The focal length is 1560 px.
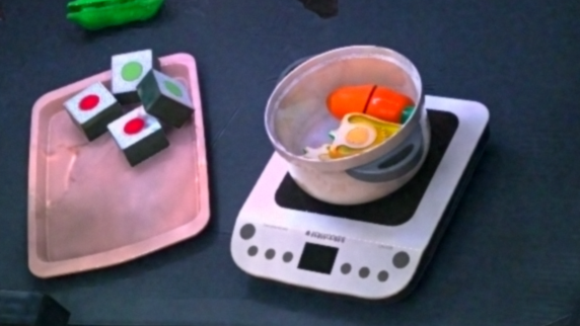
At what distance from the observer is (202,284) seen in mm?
1158

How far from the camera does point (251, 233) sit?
113.5 centimetres

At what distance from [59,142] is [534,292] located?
0.454m

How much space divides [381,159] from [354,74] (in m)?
0.111

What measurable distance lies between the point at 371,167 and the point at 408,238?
0.190 feet

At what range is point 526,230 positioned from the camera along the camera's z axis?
1104 millimetres

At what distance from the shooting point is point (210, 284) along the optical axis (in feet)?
3.792

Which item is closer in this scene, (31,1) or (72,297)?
(72,297)

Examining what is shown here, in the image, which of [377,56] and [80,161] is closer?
[377,56]

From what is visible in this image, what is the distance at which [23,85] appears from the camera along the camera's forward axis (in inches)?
54.66

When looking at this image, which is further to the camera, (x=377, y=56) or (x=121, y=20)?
(x=121, y=20)

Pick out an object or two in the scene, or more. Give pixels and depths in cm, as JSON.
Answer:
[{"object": "block", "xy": [144, 128], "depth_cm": 126.2}]

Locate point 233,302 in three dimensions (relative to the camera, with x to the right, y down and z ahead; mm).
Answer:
(-41, 102, 1137)

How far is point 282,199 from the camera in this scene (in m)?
1.145

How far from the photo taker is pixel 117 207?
124.0 centimetres

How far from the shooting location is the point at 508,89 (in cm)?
120.6

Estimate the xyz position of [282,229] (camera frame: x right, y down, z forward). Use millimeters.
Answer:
(-6, 48, 1126)

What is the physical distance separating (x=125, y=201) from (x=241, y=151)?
0.102 meters
